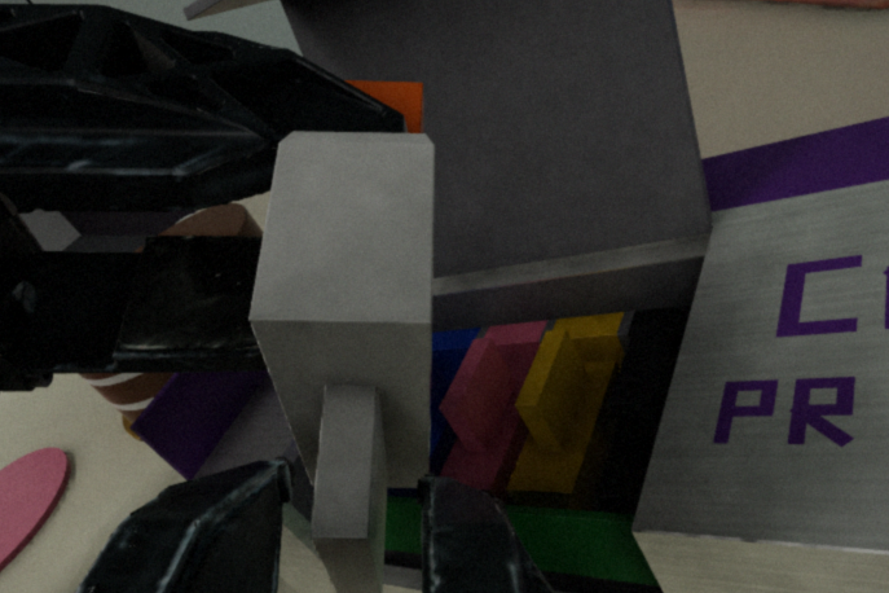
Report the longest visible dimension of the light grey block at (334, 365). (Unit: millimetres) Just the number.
54
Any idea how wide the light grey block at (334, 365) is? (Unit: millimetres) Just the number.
18
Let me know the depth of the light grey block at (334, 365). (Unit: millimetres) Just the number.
75
